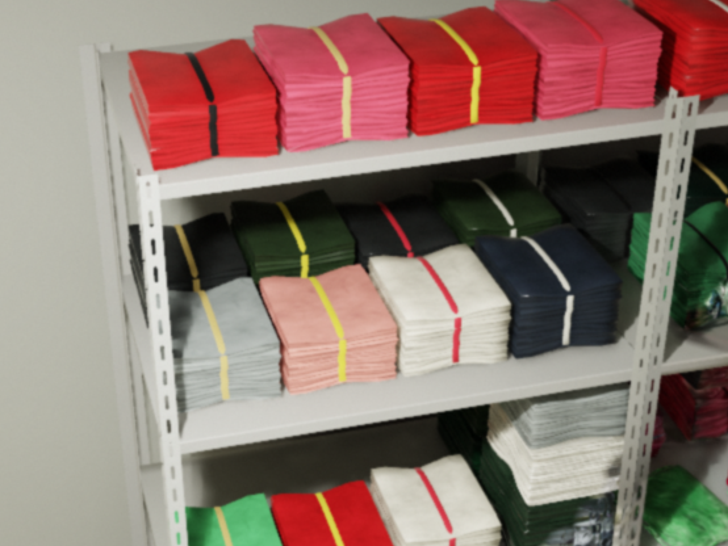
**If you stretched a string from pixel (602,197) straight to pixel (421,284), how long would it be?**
around 1.7 feet

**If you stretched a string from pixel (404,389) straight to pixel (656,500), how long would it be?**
around 2.6 feet

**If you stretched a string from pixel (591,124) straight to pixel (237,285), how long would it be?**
around 2.4 feet

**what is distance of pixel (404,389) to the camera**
around 7.9 feet

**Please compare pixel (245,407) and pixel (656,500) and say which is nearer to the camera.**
pixel (245,407)

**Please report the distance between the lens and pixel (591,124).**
around 7.3 feet

